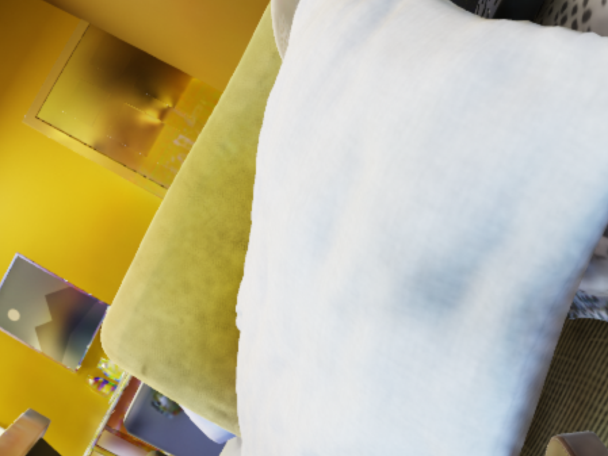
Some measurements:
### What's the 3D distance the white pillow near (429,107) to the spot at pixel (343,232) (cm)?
4.6

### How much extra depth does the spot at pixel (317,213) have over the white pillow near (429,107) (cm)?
4.1

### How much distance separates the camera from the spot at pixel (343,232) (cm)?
18.3

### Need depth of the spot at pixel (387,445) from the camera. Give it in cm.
18.0

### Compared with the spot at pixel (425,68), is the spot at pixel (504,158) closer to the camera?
yes

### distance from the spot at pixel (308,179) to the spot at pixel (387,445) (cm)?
8.2

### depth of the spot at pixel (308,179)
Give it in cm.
20.0

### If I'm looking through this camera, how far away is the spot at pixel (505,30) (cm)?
14.3

